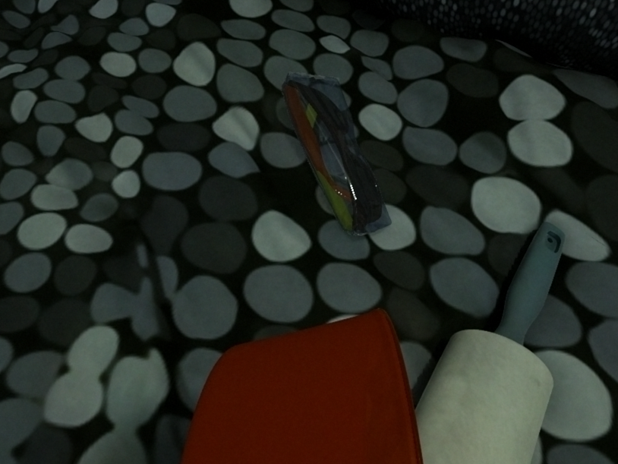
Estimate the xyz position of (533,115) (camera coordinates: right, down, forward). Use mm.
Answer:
(207, -107, 387)

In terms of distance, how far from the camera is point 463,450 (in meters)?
0.202

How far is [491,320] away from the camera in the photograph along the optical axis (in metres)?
0.304

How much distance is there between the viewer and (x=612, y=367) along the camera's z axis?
10.78 inches

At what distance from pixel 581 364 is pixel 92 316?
1.013 ft

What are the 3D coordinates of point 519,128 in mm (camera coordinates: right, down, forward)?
(193, -94, 385)

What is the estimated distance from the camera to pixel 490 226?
0.355 metres

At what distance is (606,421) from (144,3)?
0.513 metres

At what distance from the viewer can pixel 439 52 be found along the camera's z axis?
44.8 centimetres

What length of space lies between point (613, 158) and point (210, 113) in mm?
359

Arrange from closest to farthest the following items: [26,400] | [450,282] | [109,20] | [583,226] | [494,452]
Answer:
[494,452]
[26,400]
[450,282]
[583,226]
[109,20]

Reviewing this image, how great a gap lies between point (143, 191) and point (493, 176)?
0.951 feet

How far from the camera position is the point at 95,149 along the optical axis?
1.158 ft

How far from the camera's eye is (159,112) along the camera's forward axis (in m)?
0.386

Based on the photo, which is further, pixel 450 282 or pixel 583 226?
pixel 583 226

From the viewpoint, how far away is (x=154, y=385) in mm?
231

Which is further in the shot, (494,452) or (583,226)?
(583,226)
